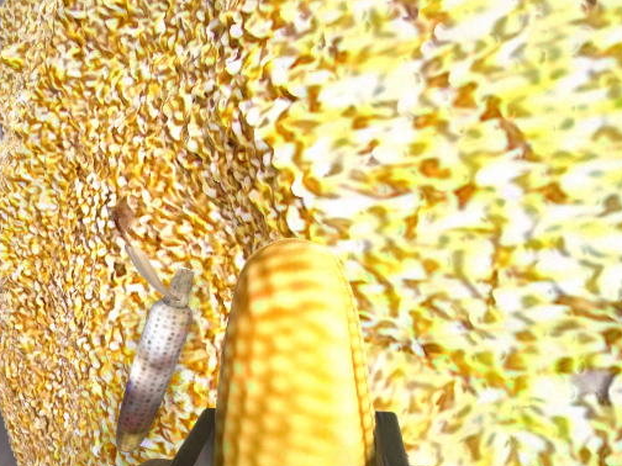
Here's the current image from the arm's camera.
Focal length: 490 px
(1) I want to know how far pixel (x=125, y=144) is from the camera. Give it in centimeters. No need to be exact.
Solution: Roughly 43 centimeters
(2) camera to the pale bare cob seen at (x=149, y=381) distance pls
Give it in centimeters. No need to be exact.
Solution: Roughly 37 centimeters
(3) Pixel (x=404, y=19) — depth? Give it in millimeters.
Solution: Roughly 271 millimeters
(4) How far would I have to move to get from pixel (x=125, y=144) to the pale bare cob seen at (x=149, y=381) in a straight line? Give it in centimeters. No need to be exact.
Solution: Roughly 20 centimeters
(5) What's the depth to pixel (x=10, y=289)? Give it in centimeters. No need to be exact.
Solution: Roughly 55 centimeters
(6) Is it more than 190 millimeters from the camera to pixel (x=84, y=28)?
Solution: Yep
